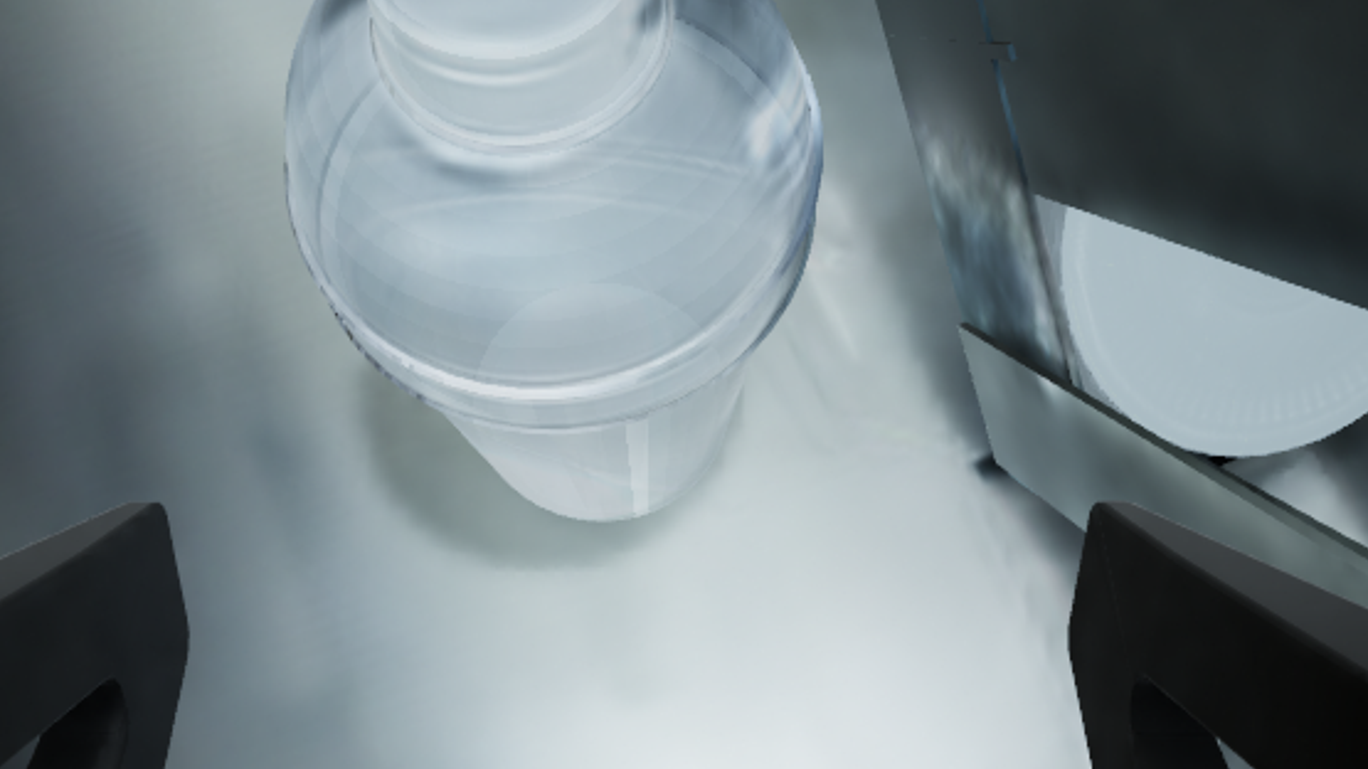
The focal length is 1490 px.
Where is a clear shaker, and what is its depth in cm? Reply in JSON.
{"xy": [607, 267], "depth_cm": 22.2}
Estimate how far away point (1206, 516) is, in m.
0.258
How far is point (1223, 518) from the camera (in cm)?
25.2
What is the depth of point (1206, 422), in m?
0.314
